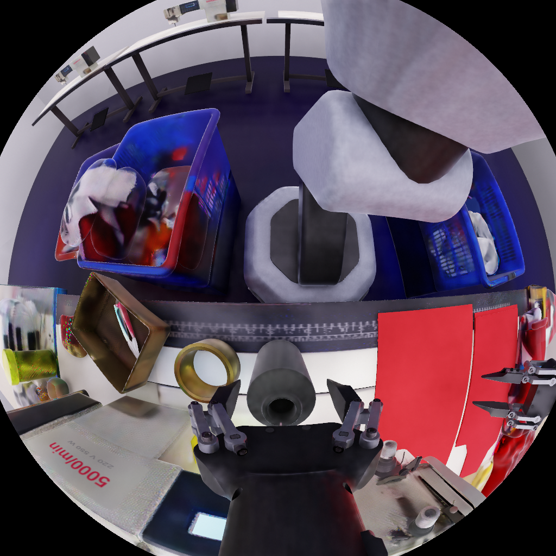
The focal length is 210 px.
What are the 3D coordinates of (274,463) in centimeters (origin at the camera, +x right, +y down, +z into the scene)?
(-0.2, 8.1, 6.6)

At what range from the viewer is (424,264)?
76.5 centimetres

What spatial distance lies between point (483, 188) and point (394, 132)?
39.93 inches

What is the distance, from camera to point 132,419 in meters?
0.183

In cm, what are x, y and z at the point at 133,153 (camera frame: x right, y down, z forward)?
(-55.3, -47.4, 56.5)

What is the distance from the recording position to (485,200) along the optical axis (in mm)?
570

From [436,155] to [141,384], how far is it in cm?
43.8

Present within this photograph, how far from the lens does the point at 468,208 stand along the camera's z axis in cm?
68.7

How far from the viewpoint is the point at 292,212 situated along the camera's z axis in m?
0.718

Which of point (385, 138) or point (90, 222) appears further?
point (90, 222)

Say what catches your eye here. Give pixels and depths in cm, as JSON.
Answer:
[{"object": "gold hollow cylinder", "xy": [228, 357], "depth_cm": 22.9}, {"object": "brown box", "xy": [95, 319], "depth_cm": 25.7}, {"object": "grey hollow cylinder", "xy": [278, 405], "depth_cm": 13.9}]

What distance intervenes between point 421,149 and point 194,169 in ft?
1.672

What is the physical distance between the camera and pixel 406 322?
269 mm

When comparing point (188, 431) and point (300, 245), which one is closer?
point (188, 431)

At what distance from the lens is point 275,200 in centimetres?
73.3

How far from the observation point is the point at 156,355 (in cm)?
25.6

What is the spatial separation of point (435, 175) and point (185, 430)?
39.0 centimetres
